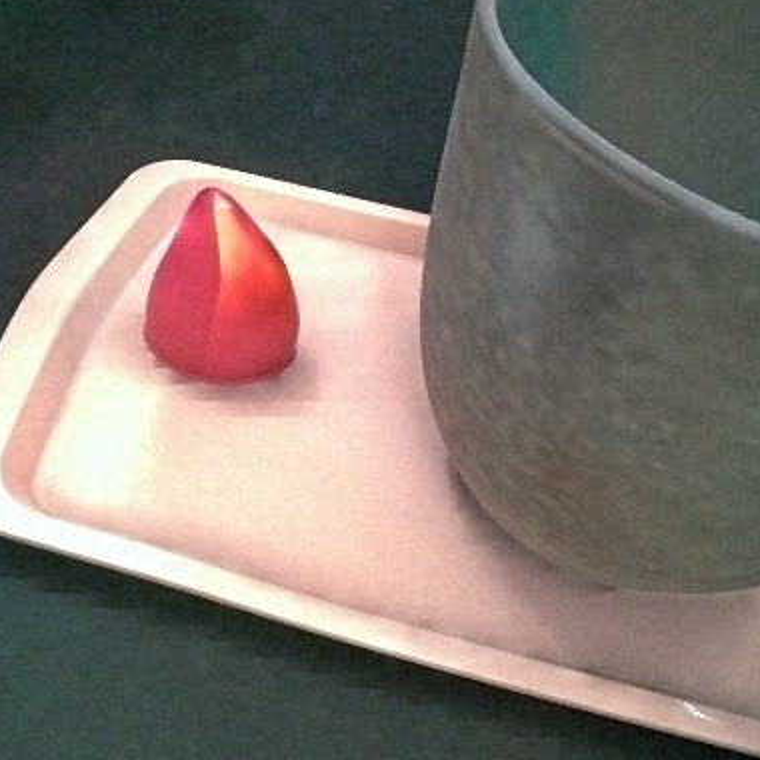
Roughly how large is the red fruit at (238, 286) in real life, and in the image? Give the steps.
Real size ≈ 4.3 cm
Edges: (192, 379), (265, 234)
Size in pixels = √((265 - 192)² + (379 - 234)²) = 162 px
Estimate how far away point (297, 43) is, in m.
0.380
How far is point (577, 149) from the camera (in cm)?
12.9
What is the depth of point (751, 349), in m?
0.127
